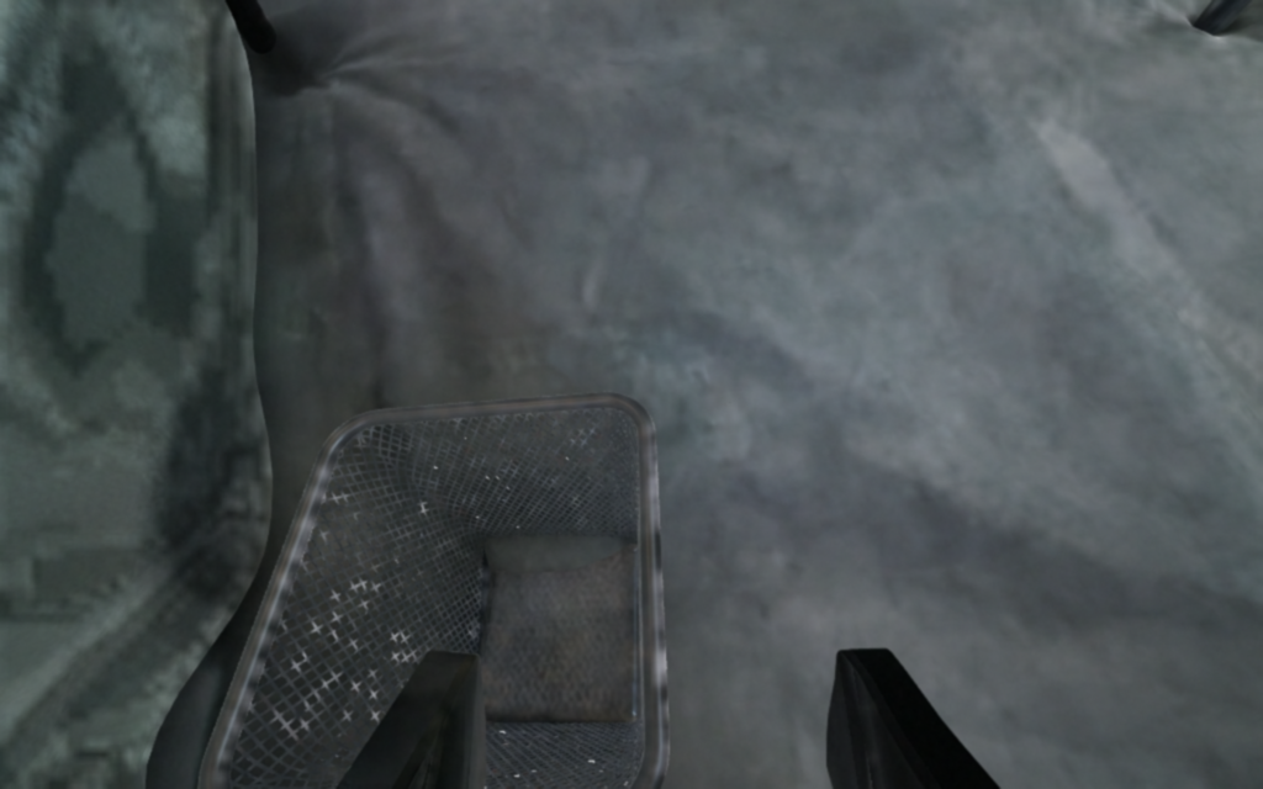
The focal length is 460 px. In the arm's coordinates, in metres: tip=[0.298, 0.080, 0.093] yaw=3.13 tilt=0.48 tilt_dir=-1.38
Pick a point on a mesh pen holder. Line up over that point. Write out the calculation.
Mesh pen holder: pixel (603, 656)
Spot straight below the gripper: (674, 610)
Gap right in the picture ≈ -0.029 m
Gap up in the picture ≈ -0.017 m
Picture right, in the arm's axes = (cos(yaw), sin(yaw)) = (cos(3.13), sin(3.13)) = (-1.000, 0.012)
Picture up, in the arm's axes = (-sin(yaw), cos(yaw)) = (-0.012, -1.000)
Move = gap right · picture right + gap up · picture up = -0.029 · (-1.000, 0.012) + (-0.017) · (-0.012, -1.000) = (0.029, 0.017) m
Target = tip + move = (0.298, 0.080) + (0.029, 0.017) = (0.327, 0.097) m
Length of the move = √(0.029² + 0.017²) = 0.034 m
Lined up to begin with (within 0.02 m)? 0.034 ≥ 0.02, so no
